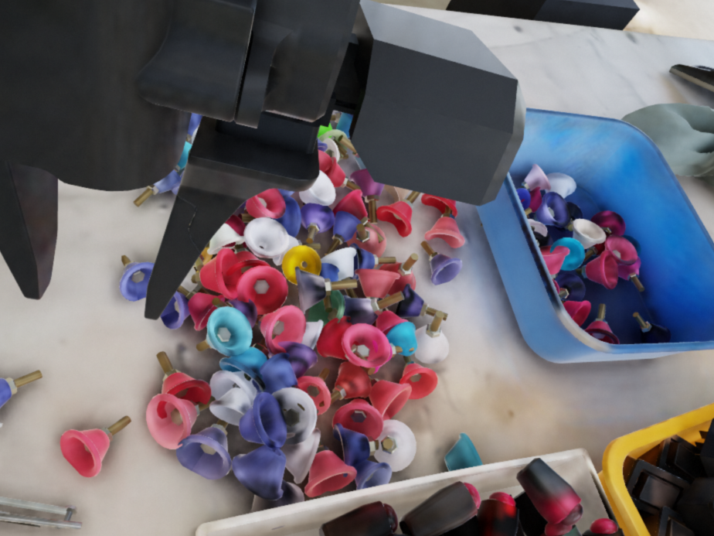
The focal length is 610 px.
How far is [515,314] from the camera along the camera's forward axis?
391 millimetres

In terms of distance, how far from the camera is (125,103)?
0.235ft

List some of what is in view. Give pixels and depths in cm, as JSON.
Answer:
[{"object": "dark purple-grey flared cup", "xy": [357, 315], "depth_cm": 33.3}, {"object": "tapered cylinder", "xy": [550, 486], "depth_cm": 28.2}]

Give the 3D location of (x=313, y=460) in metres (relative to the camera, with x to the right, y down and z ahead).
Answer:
(-0.021, 0.092, 0.294)

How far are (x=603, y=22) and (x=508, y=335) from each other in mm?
490

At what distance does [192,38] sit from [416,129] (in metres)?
0.068

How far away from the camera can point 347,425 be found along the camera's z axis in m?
0.317

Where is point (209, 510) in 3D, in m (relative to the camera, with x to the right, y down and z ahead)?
(-0.067, 0.110, 0.277)

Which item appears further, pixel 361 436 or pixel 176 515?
pixel 361 436

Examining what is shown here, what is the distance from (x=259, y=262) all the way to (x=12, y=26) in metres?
0.262

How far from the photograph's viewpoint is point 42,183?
16.6 cm

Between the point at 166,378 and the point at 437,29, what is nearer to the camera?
the point at 437,29

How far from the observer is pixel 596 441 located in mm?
369

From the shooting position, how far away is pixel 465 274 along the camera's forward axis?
401mm

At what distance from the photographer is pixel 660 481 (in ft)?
1.018

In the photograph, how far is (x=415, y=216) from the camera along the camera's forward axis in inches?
16.24

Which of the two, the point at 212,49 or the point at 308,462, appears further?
the point at 308,462
